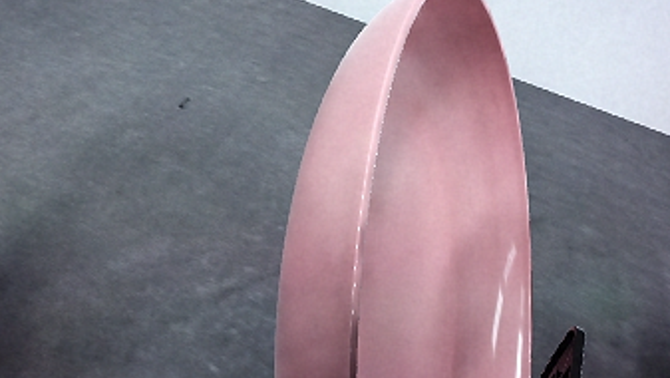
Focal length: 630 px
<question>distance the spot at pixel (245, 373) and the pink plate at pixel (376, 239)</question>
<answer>0.12 m</answer>
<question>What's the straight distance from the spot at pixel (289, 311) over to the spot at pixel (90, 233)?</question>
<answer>0.22 m</answer>
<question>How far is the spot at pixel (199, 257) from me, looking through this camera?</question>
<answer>0.32 m</answer>
